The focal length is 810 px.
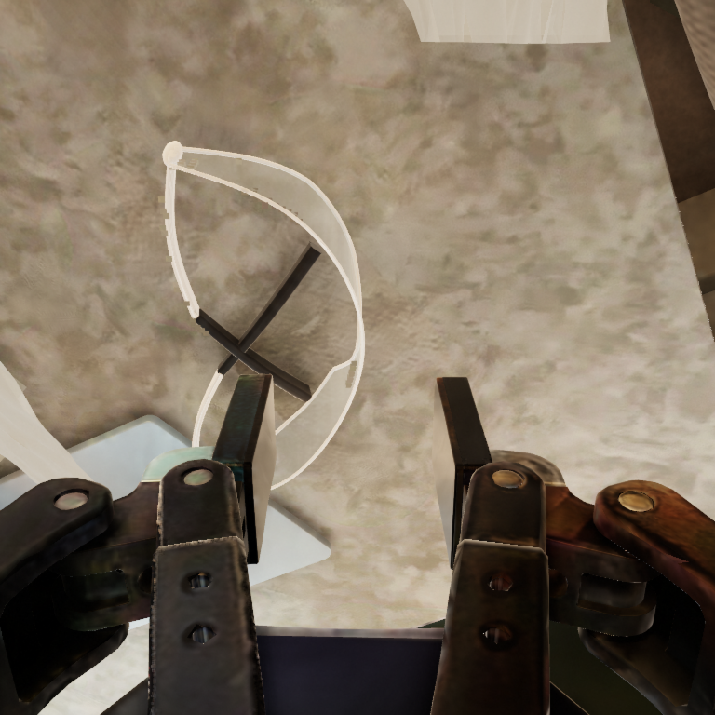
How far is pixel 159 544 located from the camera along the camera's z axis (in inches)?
4.40

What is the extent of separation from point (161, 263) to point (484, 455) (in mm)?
190

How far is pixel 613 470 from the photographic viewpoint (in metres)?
0.366

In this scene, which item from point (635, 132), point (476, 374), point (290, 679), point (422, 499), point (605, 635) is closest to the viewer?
point (290, 679)

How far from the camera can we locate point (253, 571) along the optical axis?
38.7 centimetres

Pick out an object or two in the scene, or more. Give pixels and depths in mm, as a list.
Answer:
- eyewear [264,175]: 258 mm

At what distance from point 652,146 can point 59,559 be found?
0.239m

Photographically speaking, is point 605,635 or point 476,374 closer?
point 605,635

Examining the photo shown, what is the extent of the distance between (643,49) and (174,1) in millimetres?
677

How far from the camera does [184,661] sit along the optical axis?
0.285ft

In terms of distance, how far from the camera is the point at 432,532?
0.385m

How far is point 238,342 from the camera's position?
293mm

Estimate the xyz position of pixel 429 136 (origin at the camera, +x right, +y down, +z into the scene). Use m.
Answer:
(0.024, -0.074, 0.272)

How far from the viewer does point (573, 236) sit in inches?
11.66

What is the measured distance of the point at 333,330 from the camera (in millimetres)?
316

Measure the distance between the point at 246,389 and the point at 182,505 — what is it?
0.044m

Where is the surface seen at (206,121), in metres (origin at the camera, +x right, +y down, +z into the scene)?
(-0.050, -0.078, 0.266)

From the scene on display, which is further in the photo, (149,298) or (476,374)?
(476,374)
